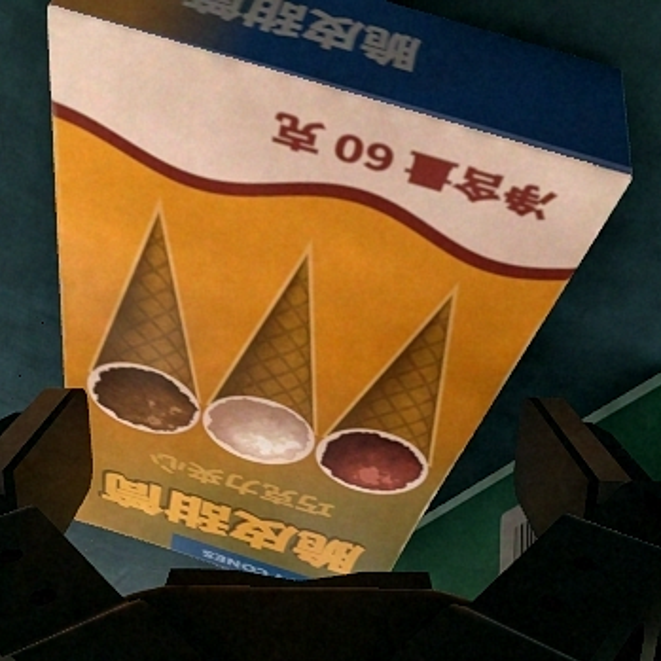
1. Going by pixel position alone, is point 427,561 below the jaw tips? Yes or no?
yes
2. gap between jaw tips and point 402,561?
92 mm
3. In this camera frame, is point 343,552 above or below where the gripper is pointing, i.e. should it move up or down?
down
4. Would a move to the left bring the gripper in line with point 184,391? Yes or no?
yes
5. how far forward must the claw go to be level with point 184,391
6 mm
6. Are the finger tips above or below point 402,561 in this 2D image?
above
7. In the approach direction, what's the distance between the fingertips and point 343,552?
22 mm
